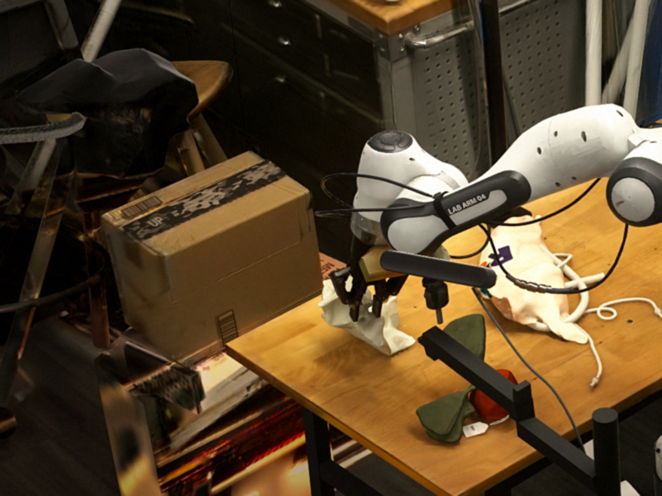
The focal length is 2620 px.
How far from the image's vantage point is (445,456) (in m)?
4.108

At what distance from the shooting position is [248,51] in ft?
18.981

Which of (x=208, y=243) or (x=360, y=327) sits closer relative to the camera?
(x=360, y=327)

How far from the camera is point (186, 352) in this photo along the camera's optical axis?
4924 mm

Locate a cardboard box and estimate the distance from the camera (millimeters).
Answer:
[257, 230], 4919 millimeters

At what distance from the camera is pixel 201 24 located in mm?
5938

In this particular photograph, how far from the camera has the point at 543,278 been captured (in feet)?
14.403

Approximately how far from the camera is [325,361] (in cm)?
435.6

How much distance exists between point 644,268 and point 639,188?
728mm

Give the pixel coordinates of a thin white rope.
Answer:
(603, 308)

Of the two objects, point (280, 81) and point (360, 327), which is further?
point (280, 81)

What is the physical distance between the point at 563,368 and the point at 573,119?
543 mm

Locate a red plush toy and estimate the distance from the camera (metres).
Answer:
(433, 414), 4.139 metres

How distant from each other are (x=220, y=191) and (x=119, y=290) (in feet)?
0.927

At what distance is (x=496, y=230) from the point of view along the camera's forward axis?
457.9 cm

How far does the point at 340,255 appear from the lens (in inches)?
227.20

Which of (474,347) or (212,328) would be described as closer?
(474,347)

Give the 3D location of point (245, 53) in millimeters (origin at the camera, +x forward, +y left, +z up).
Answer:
(5803, 189, 431)

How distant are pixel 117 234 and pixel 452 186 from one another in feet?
3.447

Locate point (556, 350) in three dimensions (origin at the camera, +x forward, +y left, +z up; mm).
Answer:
(4323, -372, -169)
